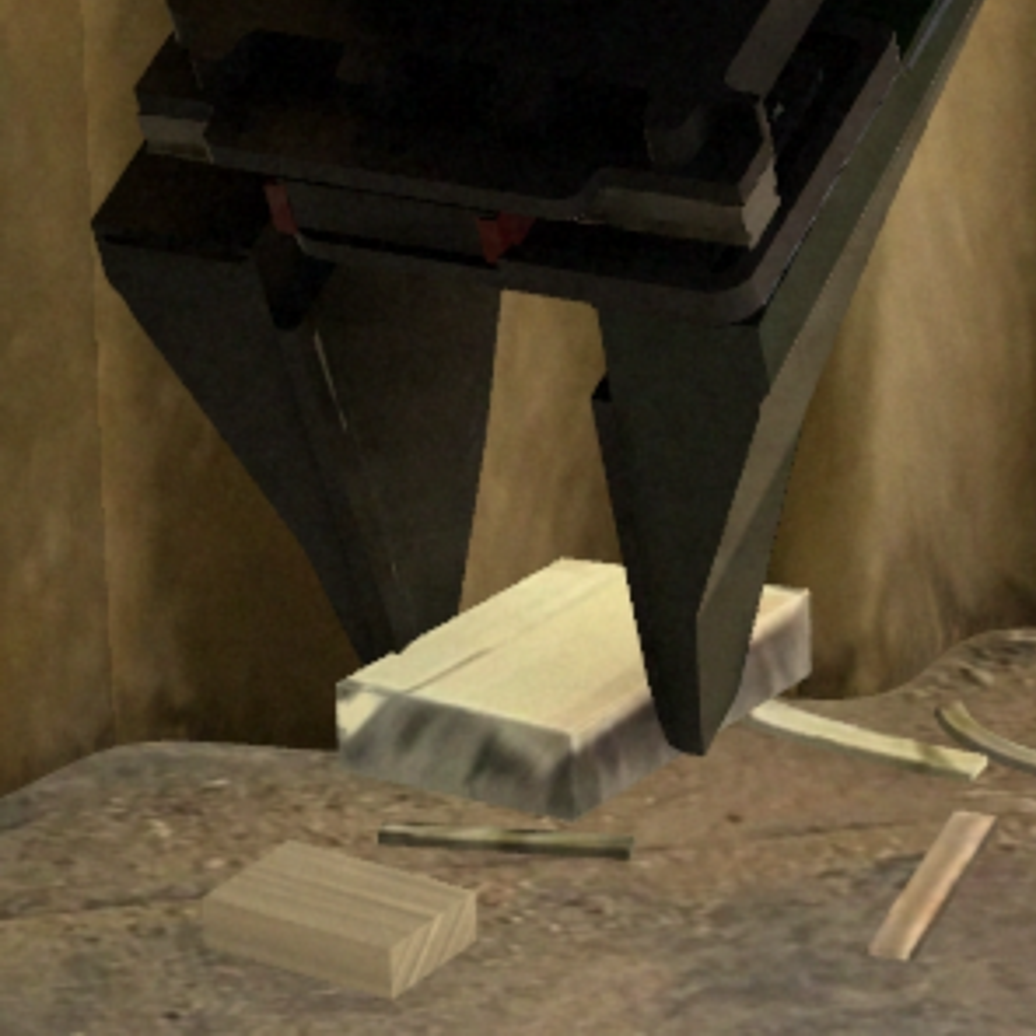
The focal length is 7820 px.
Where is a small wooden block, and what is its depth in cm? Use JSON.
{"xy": [330, 904], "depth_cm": 123.3}
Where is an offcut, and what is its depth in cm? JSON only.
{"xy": [425, 719], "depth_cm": 97.0}
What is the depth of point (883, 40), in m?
0.941
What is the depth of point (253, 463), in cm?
96.6
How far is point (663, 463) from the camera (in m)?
0.938
